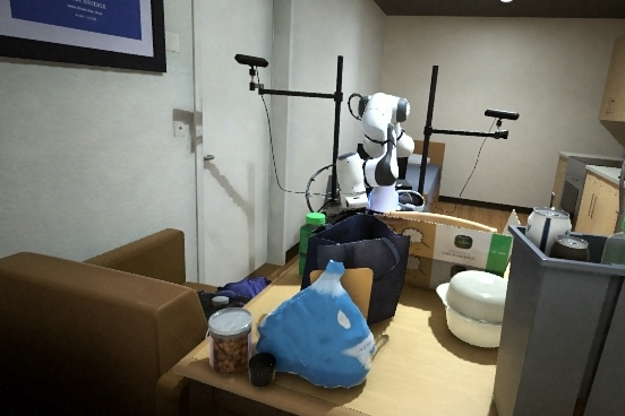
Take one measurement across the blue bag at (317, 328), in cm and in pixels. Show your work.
Physical span ≈ 20.9 cm
Opposite edges: (291, 298), (362, 380)
Apparent span = √((362 − 291)² + (380 − 298)²) = 108 px
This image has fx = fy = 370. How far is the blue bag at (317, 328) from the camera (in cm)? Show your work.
Depth = focal length × physical span ÷ apparent span = 370 × 20.9 ÷ 108 = 71.6 cm
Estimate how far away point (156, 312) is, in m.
0.841
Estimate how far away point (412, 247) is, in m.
1.136
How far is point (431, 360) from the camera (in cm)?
83.2
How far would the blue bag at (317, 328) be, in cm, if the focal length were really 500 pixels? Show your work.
Depth = focal length × physical span ÷ apparent span = 500 × 20.9 ÷ 108 = 96.8 cm
